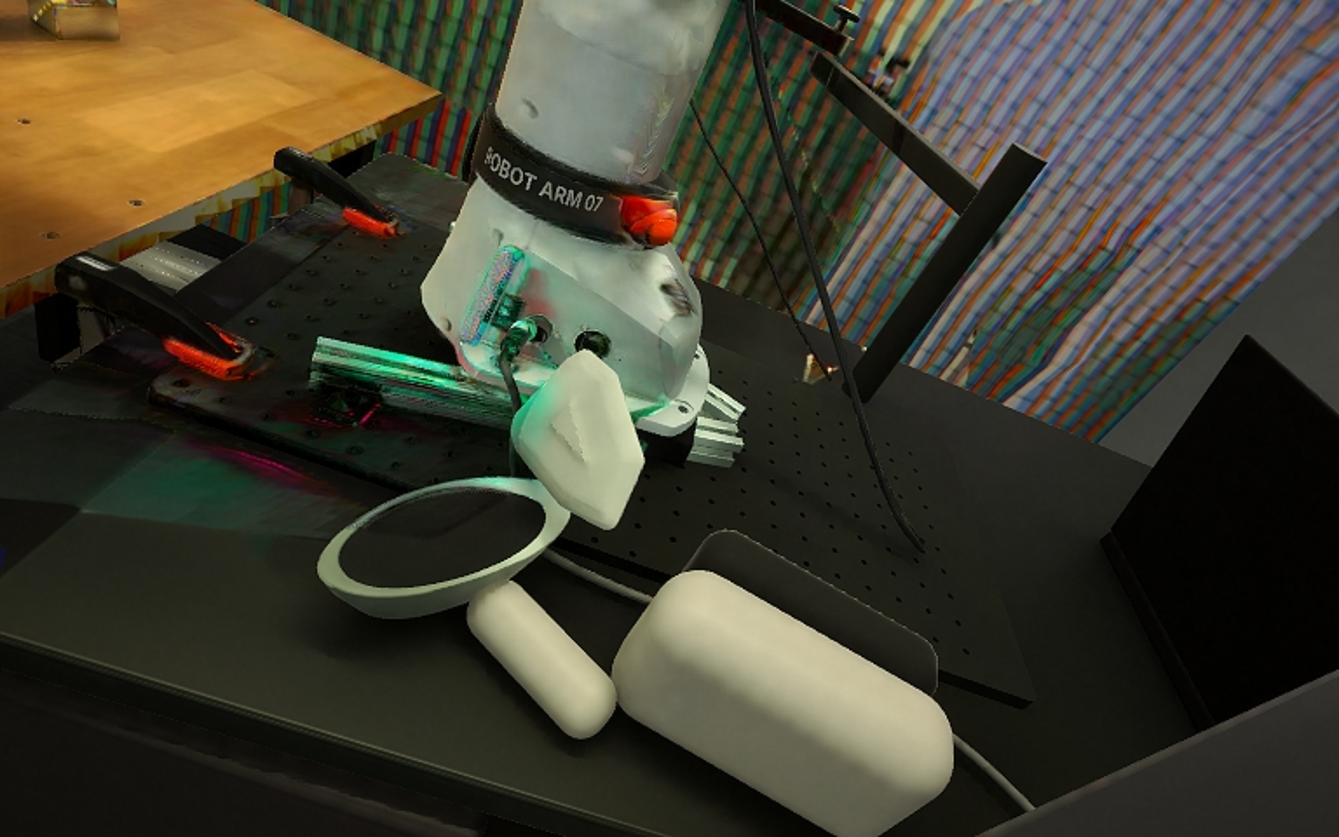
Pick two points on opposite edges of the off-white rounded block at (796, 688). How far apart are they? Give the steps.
True size ≈ 15.8 cm
Edges: (650, 604), (950, 777)
Apparent size = √((950 − 650)² + (777 − 604)²) = 346 px
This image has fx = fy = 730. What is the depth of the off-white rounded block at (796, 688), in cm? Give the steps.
Distance = focal length × true size ÷ apparent size = 730 × 15.8 ÷ 346 = 33.3 cm
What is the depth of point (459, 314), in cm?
48.1
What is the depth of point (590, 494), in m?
0.37
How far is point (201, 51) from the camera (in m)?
0.84
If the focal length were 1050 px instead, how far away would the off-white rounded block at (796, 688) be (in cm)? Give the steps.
Distance = focal length × true size ÷ apparent size = 1050 × 15.8 ÷ 346 = 47.9 cm
